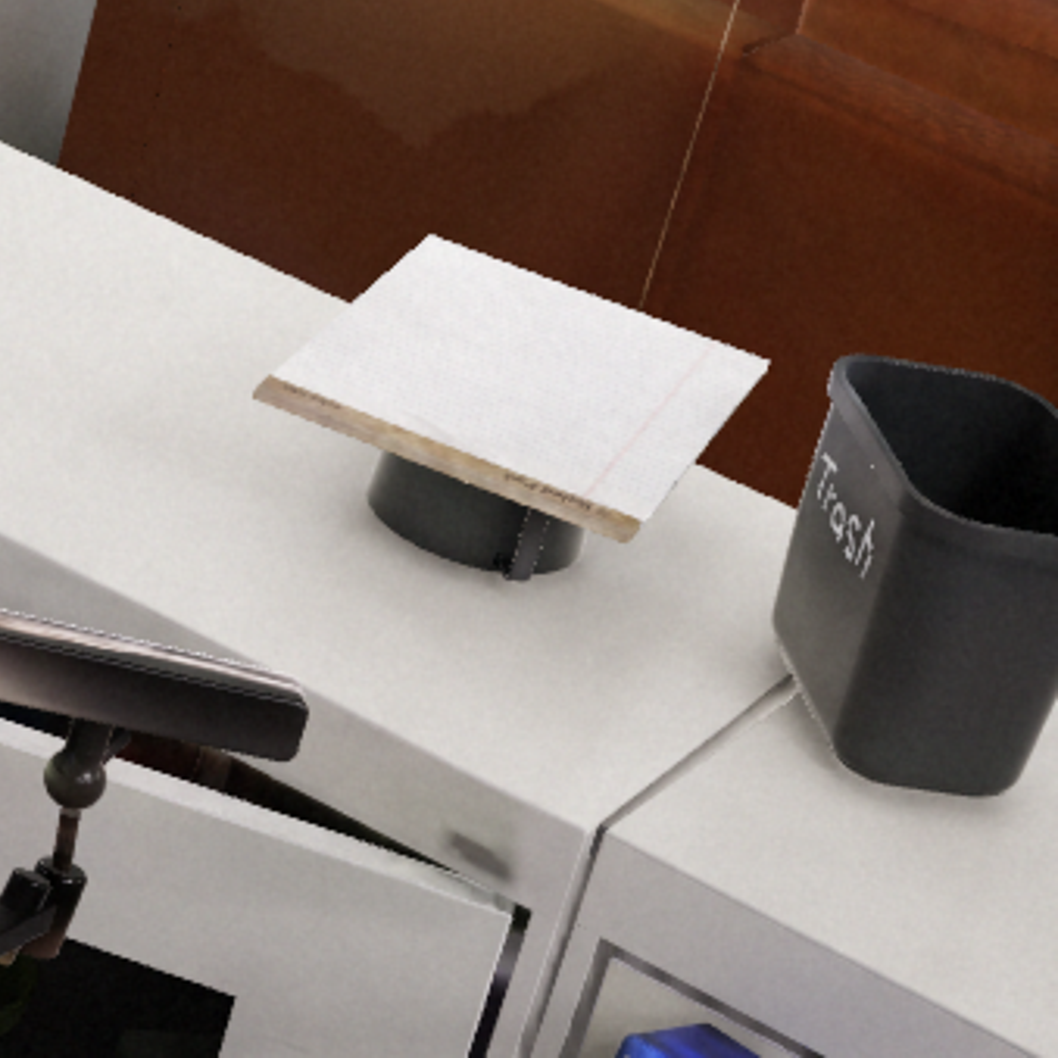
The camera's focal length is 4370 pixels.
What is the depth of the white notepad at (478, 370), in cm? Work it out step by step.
Real size ~ 21.5 cm
Opposite edges: (337, 317), (698, 453)
Size in pixels = sqrt((698 - 337)**2 + (453 - 317)**2) = 386 px
Distance = focal length * real size / size in pixels = 4370 * 21.5 / 386 = 243.4 cm
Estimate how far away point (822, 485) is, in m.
2.343
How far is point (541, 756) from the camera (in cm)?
223.7
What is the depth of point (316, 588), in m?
2.350
